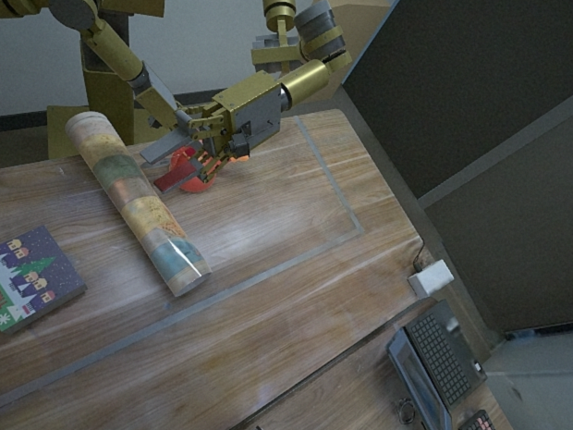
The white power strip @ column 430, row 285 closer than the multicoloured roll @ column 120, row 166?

nope

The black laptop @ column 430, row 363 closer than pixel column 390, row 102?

yep

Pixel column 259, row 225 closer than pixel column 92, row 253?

nope

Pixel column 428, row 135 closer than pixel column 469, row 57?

nope

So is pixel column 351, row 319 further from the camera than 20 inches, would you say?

yep

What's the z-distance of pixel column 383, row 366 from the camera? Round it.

Depth: 38 inches.

